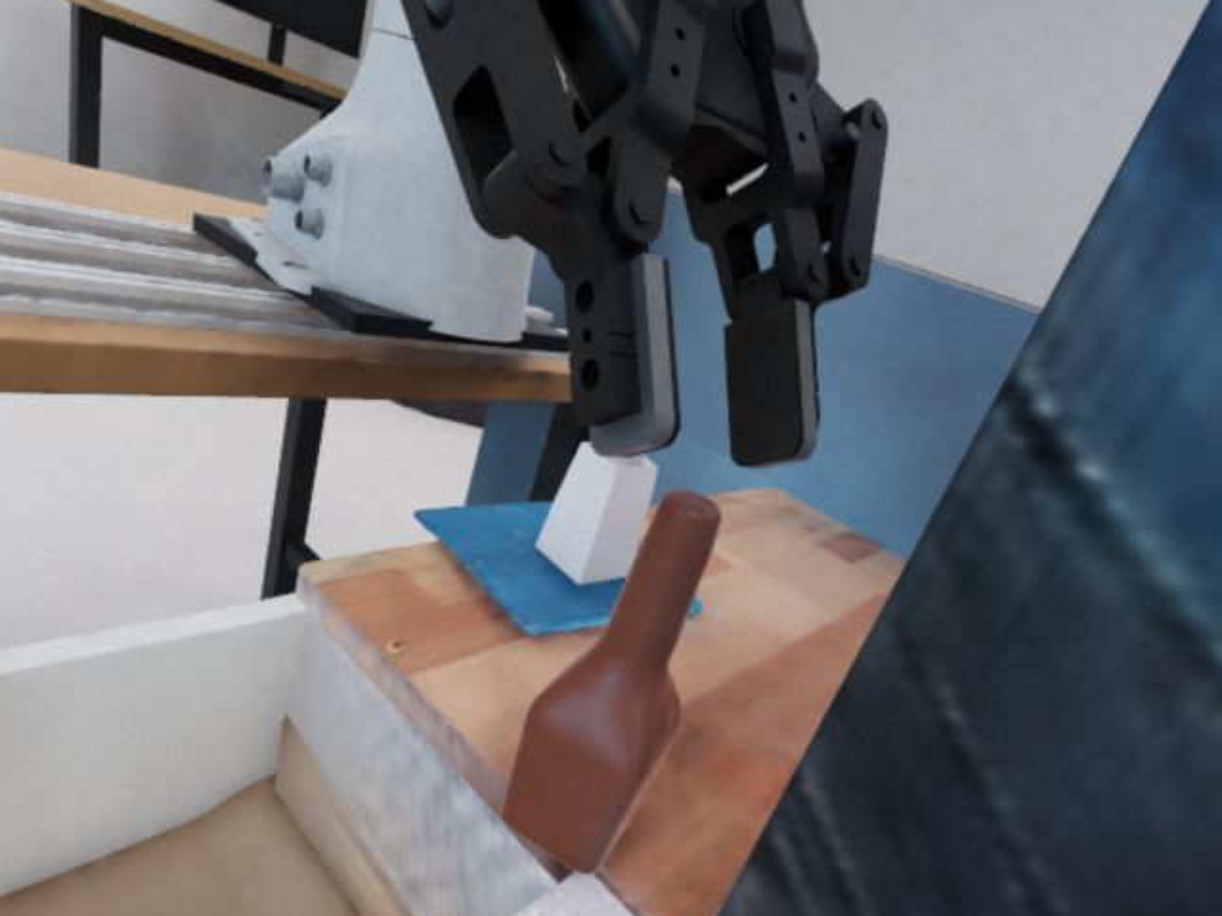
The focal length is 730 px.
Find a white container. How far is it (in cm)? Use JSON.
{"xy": [605, 496], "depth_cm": 31.3}
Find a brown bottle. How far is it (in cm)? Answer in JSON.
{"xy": [559, 775], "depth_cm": 18.4}
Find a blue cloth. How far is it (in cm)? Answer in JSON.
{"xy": [528, 576], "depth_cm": 31.6}
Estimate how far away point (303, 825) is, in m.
0.286
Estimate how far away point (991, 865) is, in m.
0.131
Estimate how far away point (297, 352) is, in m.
0.403
